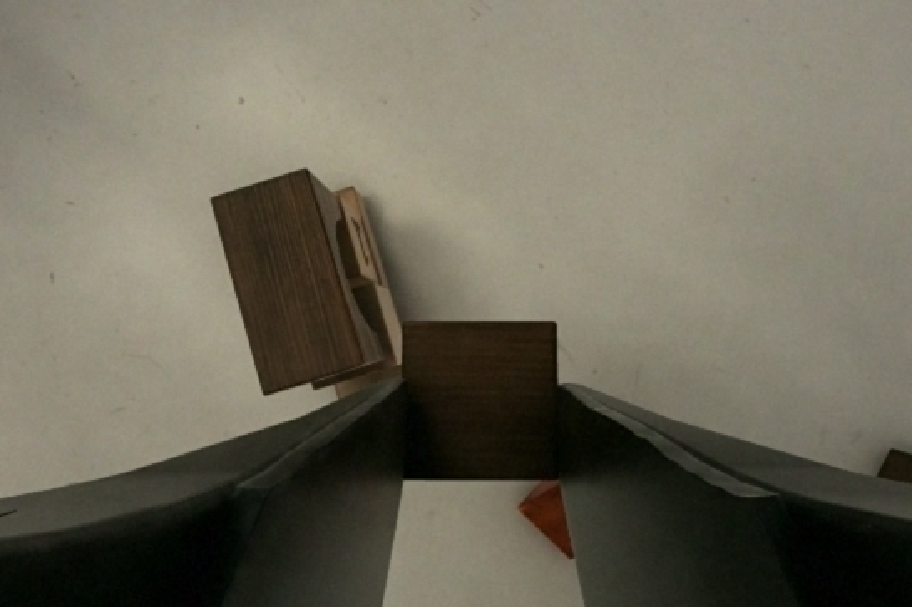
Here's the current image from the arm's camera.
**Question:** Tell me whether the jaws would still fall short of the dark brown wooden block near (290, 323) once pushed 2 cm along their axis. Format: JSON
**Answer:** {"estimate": true}

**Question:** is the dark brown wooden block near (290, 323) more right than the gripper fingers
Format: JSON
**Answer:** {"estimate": false}

